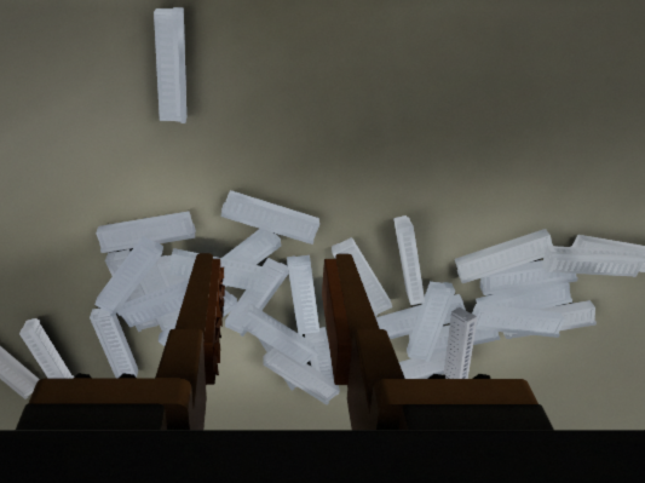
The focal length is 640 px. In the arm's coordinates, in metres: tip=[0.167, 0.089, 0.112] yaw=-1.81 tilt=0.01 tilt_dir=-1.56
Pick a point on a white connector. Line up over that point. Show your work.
White connector: pixel (580, 240)
Going straight down, the gripper lands at: (270, 211)
Gap right in the image ≈ 0.102 m
Gap up in the image ≈ -0.012 m
Image right, in the arm's axes = (cos(yaw), sin(yaw)) = (cos(-1.81), sin(-1.81)) = (-0.237, -0.972)
Image up, in the arm's axes = (-sin(yaw), cos(yaw)) = (0.972, -0.237)
Move = gap right · image right + gap up · image up = 0.102 · (-0.237, -0.972) + (-0.012) · (0.972, -0.237) = (-0.036, -0.096) m
New position = tip + move = (0.167, 0.089) + (-0.036, -0.096) = (0.131, -0.007) m
Distance to move = √((-0.036)² + (-0.096)²) = 0.103 m
Lined up before the move (within 0.02 m)? 0.103 ≥ 0.02, so no
